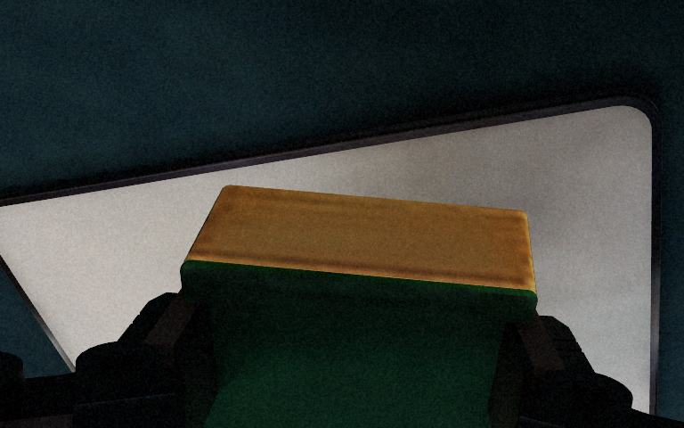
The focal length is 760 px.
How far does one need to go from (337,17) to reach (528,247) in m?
0.101

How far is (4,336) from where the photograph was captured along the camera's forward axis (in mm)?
307

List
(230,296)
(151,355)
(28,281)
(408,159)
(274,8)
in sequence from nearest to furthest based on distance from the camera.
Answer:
(151,355), (230,296), (274,8), (408,159), (28,281)

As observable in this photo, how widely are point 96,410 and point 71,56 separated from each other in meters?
0.163

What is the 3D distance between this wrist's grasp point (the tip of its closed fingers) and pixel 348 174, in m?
0.093

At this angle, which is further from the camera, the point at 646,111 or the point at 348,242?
the point at 646,111

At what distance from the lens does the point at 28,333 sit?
0.305 meters

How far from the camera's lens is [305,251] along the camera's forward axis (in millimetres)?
135

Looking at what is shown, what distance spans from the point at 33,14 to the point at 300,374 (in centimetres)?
14.1

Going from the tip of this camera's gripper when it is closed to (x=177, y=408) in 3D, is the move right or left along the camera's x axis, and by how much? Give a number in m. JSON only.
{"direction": "left", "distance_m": 0.022}

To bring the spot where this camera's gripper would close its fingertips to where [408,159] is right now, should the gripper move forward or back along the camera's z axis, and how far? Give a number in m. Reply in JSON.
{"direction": "forward", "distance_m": 0.080}

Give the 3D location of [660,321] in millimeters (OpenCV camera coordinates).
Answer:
(117, 39, 277)

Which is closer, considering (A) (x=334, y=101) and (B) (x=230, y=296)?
(B) (x=230, y=296)

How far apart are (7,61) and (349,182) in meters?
0.110

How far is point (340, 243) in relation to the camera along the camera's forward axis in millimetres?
138

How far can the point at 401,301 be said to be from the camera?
0.131 metres

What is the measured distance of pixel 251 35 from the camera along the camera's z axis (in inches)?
8.58

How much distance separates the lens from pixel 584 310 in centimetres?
26.8

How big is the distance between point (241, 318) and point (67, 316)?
175 millimetres

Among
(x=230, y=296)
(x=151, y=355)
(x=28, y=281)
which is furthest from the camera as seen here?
(x=28, y=281)

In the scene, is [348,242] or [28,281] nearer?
[348,242]

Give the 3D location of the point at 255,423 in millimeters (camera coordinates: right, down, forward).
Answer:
(-18, 43, 155)

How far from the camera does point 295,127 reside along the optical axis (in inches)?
9.30

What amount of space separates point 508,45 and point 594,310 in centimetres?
10.6

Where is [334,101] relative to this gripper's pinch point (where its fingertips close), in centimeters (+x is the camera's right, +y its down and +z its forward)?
(-0.5, -5.8, 7.7)

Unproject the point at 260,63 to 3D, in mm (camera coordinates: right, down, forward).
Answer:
(-24, -44, 223)

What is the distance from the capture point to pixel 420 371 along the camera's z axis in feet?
0.466
